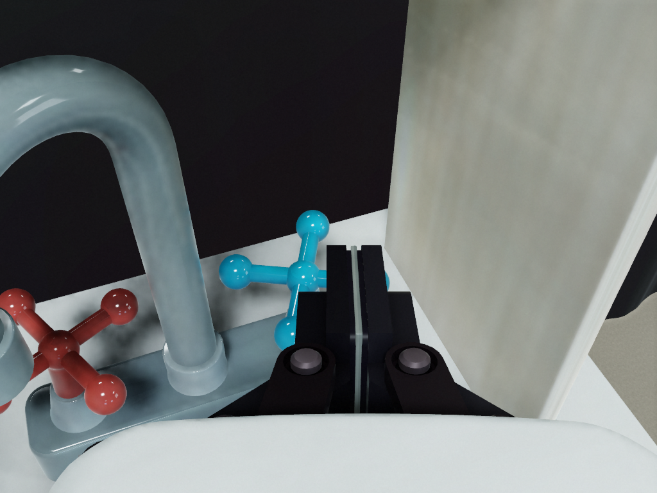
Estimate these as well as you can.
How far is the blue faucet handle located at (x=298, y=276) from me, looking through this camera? About 25.1 centimetres.
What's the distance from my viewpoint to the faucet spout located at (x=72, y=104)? About 15.6 centimetres.
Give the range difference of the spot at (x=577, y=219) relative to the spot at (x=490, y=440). About 8.1 centimetres.
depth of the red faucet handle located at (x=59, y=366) About 23.1 centimetres.
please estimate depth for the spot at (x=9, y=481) About 26.4 centimetres.
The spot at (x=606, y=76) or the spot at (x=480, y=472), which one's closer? The spot at (x=480, y=472).
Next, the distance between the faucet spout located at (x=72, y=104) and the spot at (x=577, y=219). About 13.1 centimetres.
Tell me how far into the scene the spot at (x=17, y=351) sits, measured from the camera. About 17.5 centimetres.
